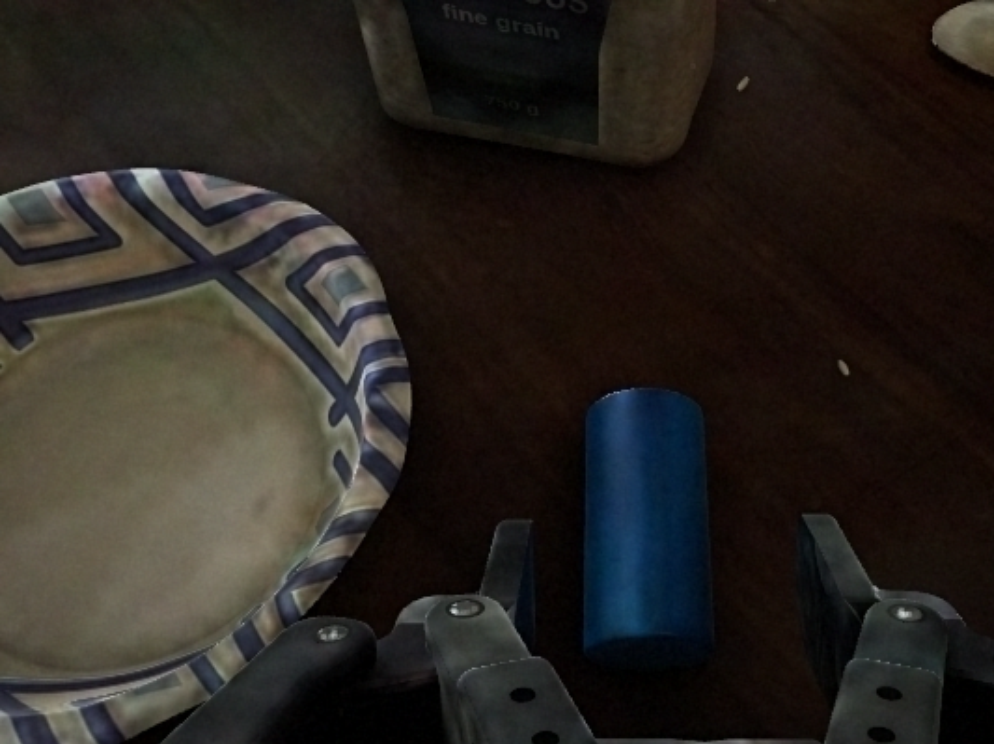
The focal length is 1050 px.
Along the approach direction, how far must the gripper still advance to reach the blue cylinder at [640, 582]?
1.9 cm
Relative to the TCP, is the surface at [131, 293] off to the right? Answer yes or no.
no
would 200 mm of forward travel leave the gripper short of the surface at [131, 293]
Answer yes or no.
no
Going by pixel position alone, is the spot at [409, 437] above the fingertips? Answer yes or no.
yes
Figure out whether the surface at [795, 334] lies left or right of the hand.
right
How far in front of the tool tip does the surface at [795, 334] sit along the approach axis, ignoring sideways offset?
9.8 cm
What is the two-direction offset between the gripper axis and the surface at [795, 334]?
4.2 cm to the right and 2.0 cm up
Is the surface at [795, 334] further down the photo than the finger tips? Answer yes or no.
no
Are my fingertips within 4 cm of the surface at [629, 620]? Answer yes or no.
yes
